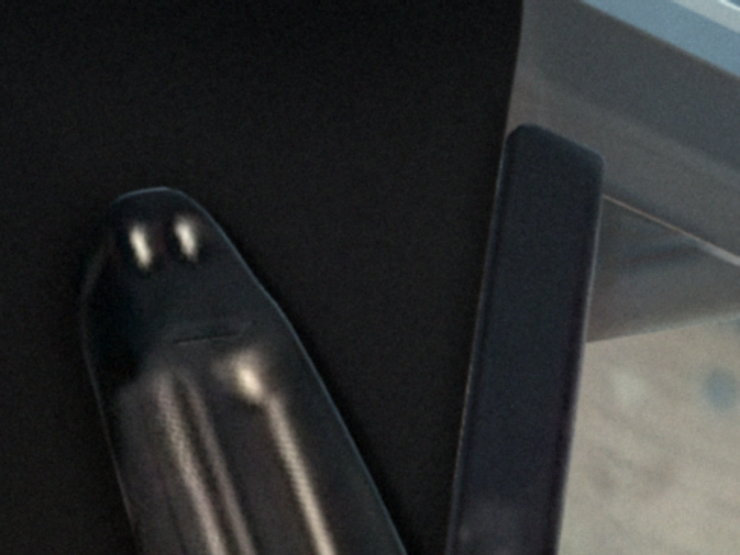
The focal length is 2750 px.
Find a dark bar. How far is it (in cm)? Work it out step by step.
Location: (554, 313)
Opposite edges: (471, 362), (582, 377)
Apparent size = √((582 - 471)² + (377 - 362)²) = 112 px
True size ≈ 1.8 cm
Depth = focal length · true size / apparent size = 2750 · 1.8 / 112 = 44.2 cm
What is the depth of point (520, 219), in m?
0.438
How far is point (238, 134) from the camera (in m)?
0.424
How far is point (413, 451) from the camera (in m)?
0.414
